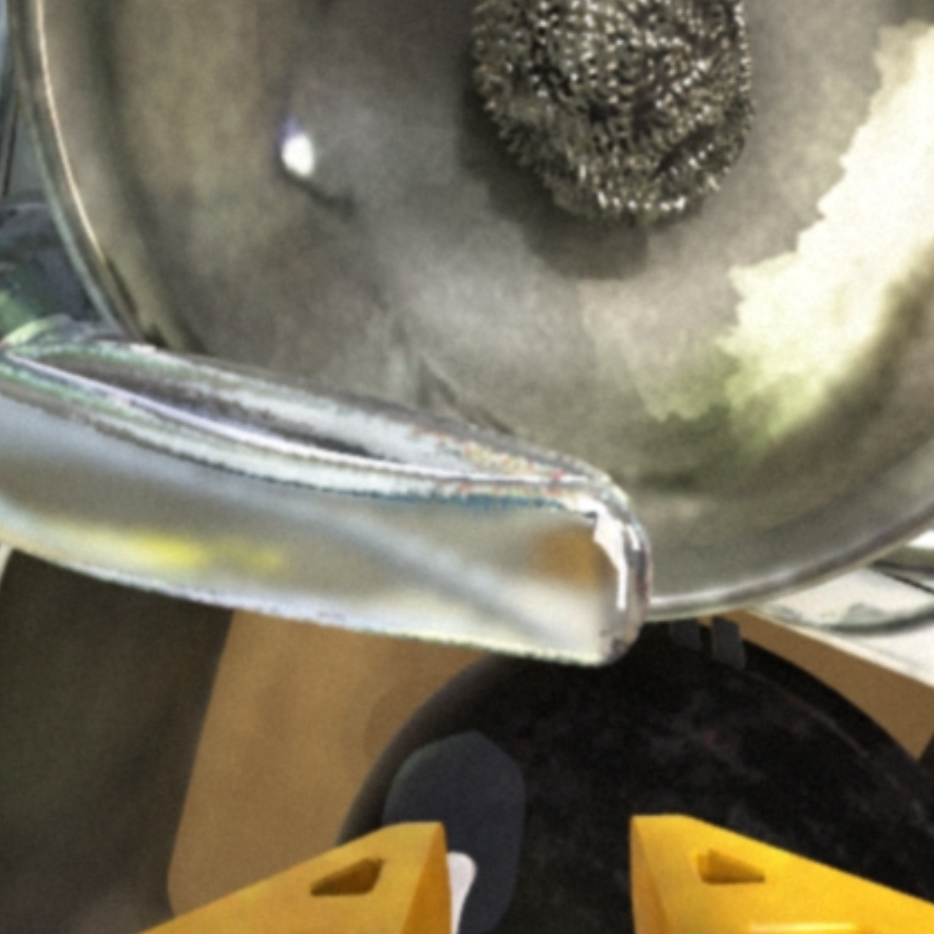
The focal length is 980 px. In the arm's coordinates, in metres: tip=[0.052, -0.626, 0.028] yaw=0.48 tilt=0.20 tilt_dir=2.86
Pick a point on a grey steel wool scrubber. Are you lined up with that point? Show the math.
Grey steel wool scrubber: pixel (622, 30)
Going straight down, the gripper lands at: (575, 645)
Error right in the picture ≈ 0.005 m
Error up in the picture ≈ 0.083 m
Picture right, in the arm's axes = (cos(yaw), sin(yaw)) = (cos(0.48), sin(0.48)) = (0.887, 0.462)
Picture up, in the arm's axes = (-sin(yaw), cos(yaw)) = (-0.462, 0.887)
Move = error right × picture right + error up × picture up = 0.005 × (0.887, 0.462) + 0.083 × (-0.462, 0.887) = (-0.034, 0.076) m
New position = tip + move = (0.052, -0.626) + (-0.034, 0.076) = (0.018, -0.550) m
Distance to move = √((-0.034)² + 0.076²) = 0.083 m
Lined up (within 0.02 m)? 0.083 ≥ 0.02, so no
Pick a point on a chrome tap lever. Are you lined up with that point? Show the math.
Chrome tap lever: pixel (139, 510)
Going straight down, the gripper lands at: (575, 645)
Error right in the picture ≈ -0.066 m
Error up in the picture ≈ 0.016 m
Picture right, in the arm's axes = (cos(yaw), sin(yaw)) = (cos(0.48), sin(0.48)) = (0.887, 0.462)
Picture up, in the arm's axes = (-sin(yaw), cos(yaw)) = (-0.462, 0.887)
Move = error right × picture right + error up × picture up = -0.066 × (0.887, 0.462) + 0.016 × (-0.462, 0.887) = (-0.066, -0.016) m
New position = tip + move = (0.052, -0.626) + (-0.066, -0.016) = (-0.014, -0.642) m
Distance to move = √((-0.066)² + (-0.016)²) = 0.068 m
Lined up (within 0.02 m)? 0.068 ≥ 0.02, so no
